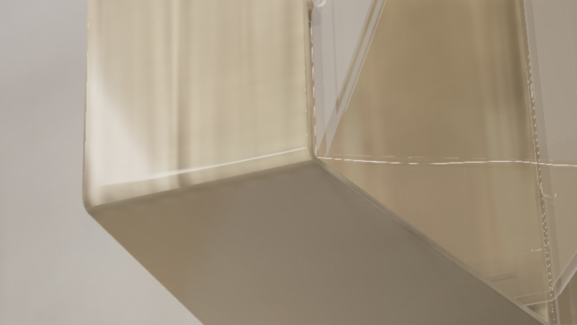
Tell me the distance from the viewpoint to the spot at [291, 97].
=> 501mm.
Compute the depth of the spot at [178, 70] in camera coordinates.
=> I'd say 518mm.
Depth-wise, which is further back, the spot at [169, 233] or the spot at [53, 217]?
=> The spot at [53, 217] is the farther one.
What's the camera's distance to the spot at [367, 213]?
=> About 515mm.
